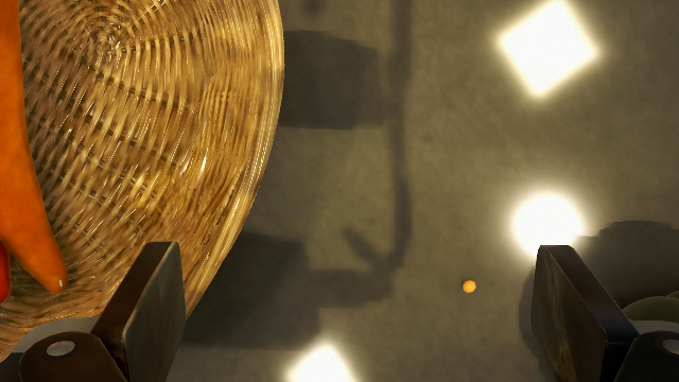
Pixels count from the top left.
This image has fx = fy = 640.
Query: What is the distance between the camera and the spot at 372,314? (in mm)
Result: 275 millimeters
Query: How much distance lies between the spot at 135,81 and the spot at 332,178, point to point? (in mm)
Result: 88 millimeters
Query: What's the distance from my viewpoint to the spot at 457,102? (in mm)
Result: 258 millimeters
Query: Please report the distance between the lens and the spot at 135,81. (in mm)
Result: 254 millimeters
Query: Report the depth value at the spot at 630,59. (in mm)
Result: 254 millimeters
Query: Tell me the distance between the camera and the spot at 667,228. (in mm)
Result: 265 millimeters
